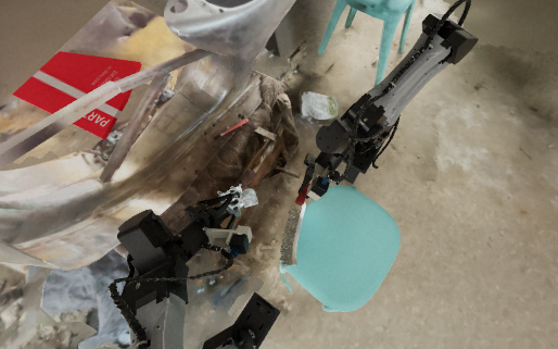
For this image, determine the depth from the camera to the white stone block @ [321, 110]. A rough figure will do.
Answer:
about 50 inches
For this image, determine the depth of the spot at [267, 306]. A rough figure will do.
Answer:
about 27 inches
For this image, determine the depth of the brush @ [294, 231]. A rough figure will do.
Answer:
about 25 inches
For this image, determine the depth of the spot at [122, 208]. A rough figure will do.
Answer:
about 28 inches
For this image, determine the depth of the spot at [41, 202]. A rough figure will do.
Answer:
about 21 inches
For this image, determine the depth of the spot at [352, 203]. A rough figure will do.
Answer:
about 30 inches
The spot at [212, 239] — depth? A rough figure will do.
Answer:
about 21 inches
